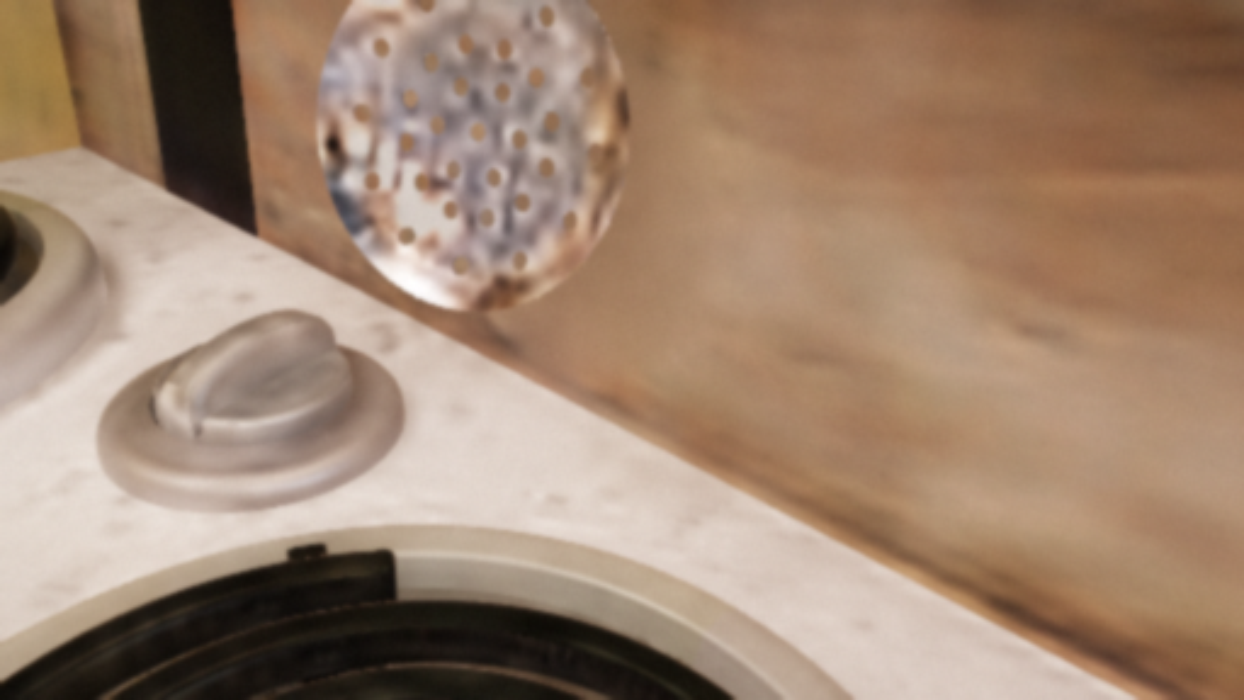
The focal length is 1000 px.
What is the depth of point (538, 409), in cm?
20.1
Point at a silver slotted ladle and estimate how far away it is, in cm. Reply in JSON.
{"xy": [560, 49], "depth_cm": 12.8}
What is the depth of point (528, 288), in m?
0.133
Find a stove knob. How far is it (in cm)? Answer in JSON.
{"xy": [261, 368], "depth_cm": 18.0}
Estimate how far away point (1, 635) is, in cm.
14.1
